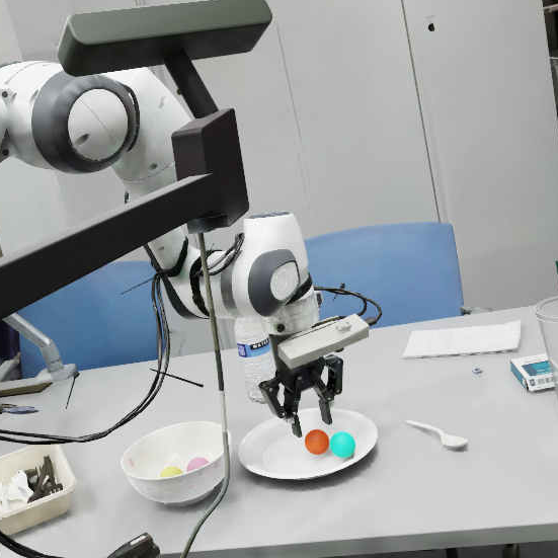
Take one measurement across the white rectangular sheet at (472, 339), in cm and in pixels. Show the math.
Real size ≈ 21.6 cm
Edges: (406, 347), (520, 335)
Size in pixels = √((520 − 406)² + (347 − 335)²) = 115 px
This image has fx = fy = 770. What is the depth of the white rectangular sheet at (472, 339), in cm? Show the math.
Depth = focal length × real size ÷ size in pixels = 770 × 21.6 ÷ 115 = 144.6 cm
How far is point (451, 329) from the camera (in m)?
1.601
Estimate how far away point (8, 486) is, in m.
1.335
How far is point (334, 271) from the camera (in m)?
2.020
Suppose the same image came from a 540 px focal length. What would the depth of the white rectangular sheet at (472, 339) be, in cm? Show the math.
Depth = focal length × real size ÷ size in pixels = 540 × 21.6 ÷ 115 = 101.4 cm
